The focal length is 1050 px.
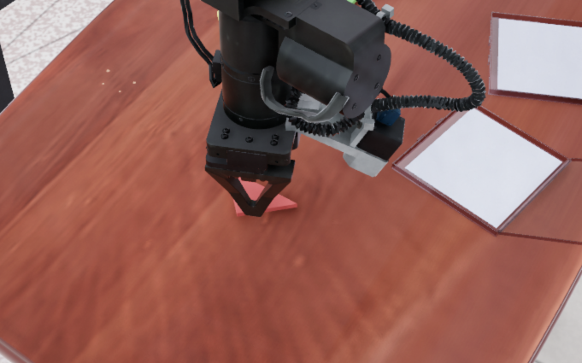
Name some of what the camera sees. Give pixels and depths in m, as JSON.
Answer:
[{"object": "clear plastic tangram case", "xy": [485, 155], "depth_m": 0.949}]

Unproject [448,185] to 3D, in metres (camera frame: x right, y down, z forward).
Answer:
(0.139, 0.004, 0.925)

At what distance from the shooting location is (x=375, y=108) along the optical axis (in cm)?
78.5

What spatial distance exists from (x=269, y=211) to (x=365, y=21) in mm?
256

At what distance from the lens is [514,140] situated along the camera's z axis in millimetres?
962

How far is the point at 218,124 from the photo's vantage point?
804mm

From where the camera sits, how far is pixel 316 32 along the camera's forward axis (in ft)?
2.278

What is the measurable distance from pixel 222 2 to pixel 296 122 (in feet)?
0.394

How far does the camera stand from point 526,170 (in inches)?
36.95

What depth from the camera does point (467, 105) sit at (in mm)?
737

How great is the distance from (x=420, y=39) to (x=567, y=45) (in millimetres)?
396

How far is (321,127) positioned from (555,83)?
32.9 cm

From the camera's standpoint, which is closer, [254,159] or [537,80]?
[254,159]

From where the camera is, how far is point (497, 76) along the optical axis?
3.331 ft

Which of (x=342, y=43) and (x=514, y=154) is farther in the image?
(x=514, y=154)

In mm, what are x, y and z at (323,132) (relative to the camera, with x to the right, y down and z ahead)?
(24, -36, 784)

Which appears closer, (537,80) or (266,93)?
(266,93)

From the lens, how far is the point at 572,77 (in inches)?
40.02
